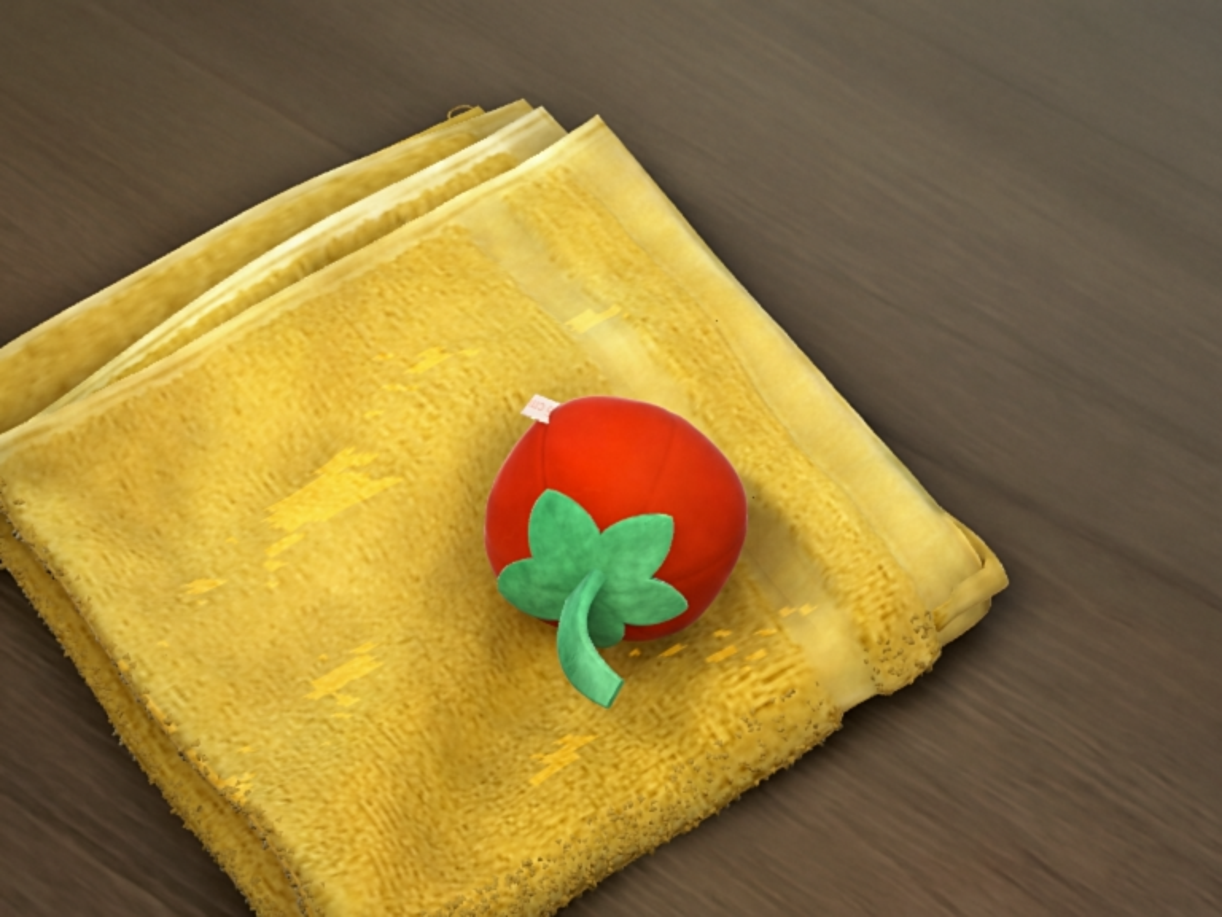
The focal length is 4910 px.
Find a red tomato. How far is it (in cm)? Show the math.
Location: (616, 478)
Endpoints: (515, 608), (695, 428)
Apparent size = sqrt((695 - 515)^2 + (608 - 428)^2) = 255 px
Actual size ≈ 5.4 cm
Distance from the camera = focal length * actual size / apparent size = 4910 * 5.4 / 255 = 104.0 cm
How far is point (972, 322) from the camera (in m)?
1.124
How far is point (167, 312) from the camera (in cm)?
110.4
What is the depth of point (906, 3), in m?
1.170
